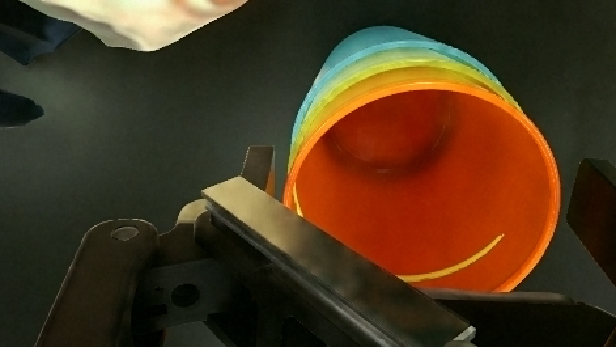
Measured from the camera, the spot at <225, 203> is 107 mm away.
Measured from the camera, the spot at <505, 8> is 253 mm away.
Measured from the camera, the spot at <564, 26> is 256 mm away.
Measured from the camera, the spot at <413, 45> is 176 mm away.
Measured from the camera, the spot at <270, 11> is 255 mm away.
Measured from the camera, the spot at <75, 135> is 283 mm away.
